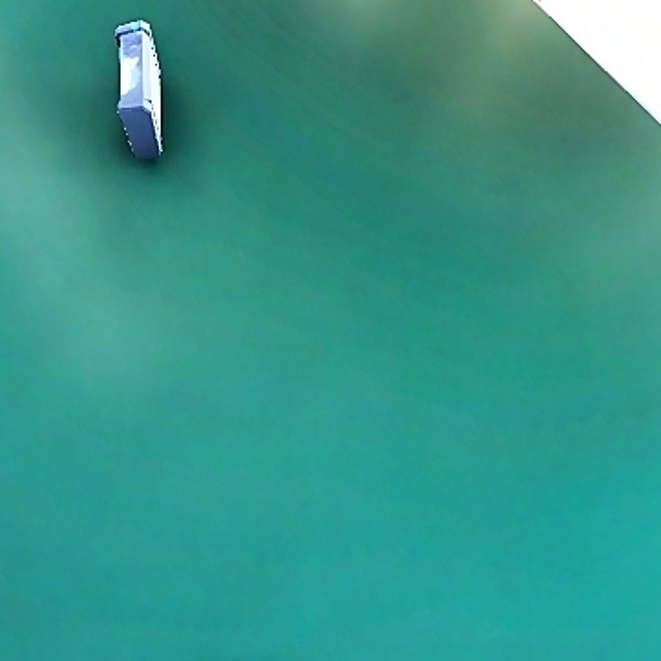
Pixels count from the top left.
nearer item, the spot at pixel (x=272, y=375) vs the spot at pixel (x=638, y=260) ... The spot at pixel (x=272, y=375).
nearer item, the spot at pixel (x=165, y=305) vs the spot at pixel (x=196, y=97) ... The spot at pixel (x=165, y=305).
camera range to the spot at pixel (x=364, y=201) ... 0.230m.
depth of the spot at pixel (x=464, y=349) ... 0.215m.
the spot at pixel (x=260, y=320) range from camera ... 0.209m.
